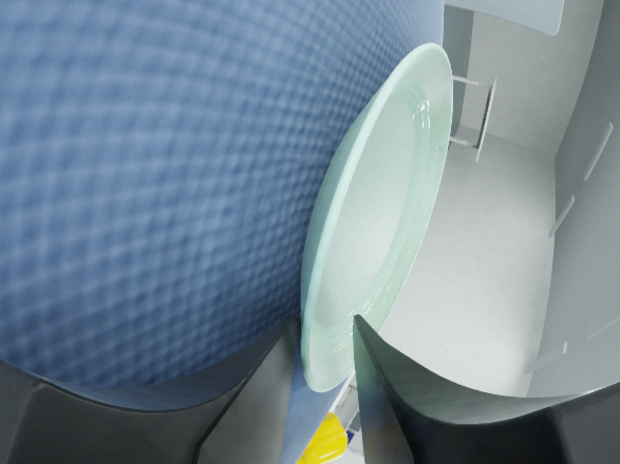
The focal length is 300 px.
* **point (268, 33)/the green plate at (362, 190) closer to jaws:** the green plate
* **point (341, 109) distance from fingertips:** 9 centimeters
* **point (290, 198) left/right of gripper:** left
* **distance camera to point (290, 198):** 10 centimeters
